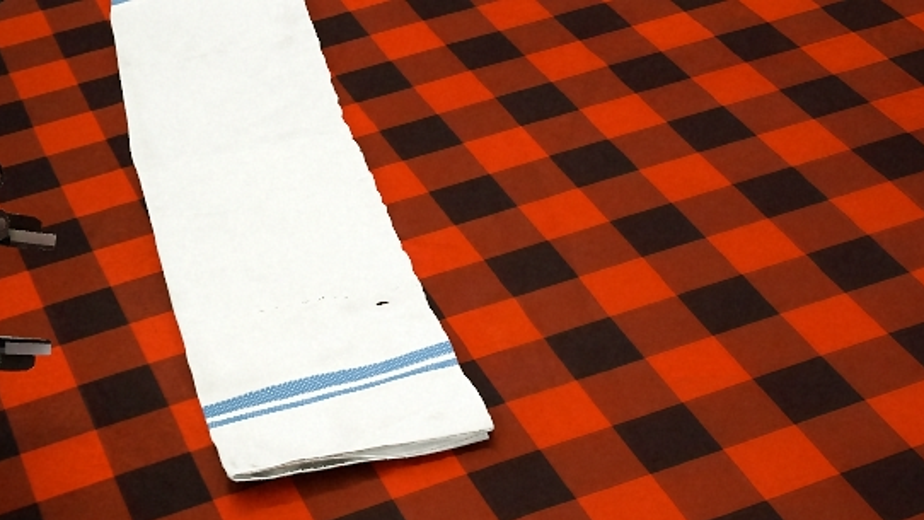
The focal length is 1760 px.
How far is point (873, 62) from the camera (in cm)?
115.2
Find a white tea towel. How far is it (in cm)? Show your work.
Location: (208, 116)
Edges: (160, 259), (381, 196)
Apparent size = √((381 - 160)² + (259 - 196)²) = 230 px
True size ≈ 13.9 cm
Distance = focal length · true size / apparent size = 1760 · 13.9 / 230 = 106.4 cm
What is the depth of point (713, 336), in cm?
95.2
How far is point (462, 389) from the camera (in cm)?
91.6
